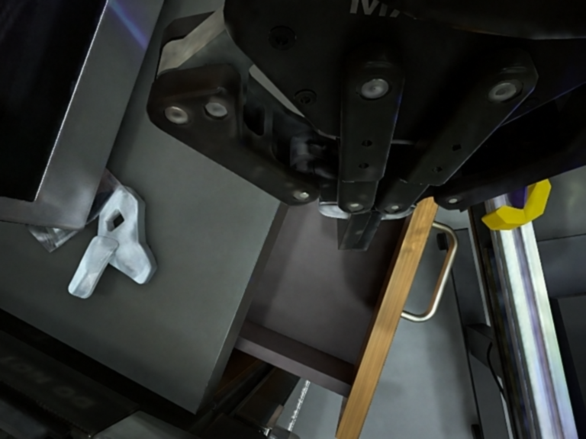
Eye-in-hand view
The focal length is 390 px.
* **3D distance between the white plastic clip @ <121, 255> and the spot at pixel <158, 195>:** 6cm
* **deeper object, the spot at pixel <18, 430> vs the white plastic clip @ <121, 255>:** the white plastic clip @ <121, 255>
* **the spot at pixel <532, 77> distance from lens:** 7cm
